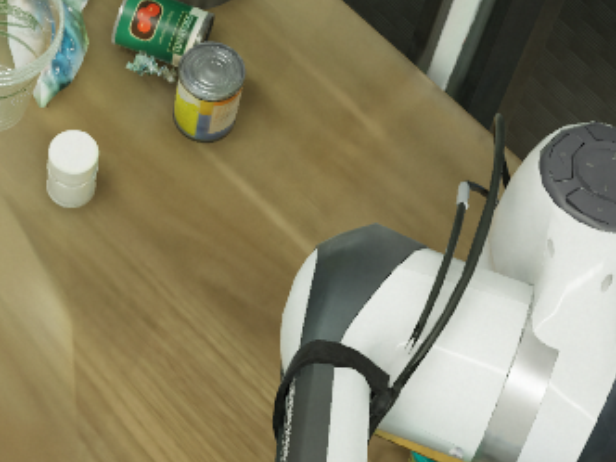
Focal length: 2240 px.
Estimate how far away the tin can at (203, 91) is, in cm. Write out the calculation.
Actual size ~ 4.6 cm
Endpoints: (176, 88), (240, 96)
Size in the image = sqrt((240 - 176)**2 + (96 - 88)**2) = 64 px
Distance = focal length * actual size / size in the image = 2240 * 4.6 / 64 = 161.0 cm
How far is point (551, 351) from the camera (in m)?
1.082
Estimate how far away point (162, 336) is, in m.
1.538
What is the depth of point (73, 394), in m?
1.517
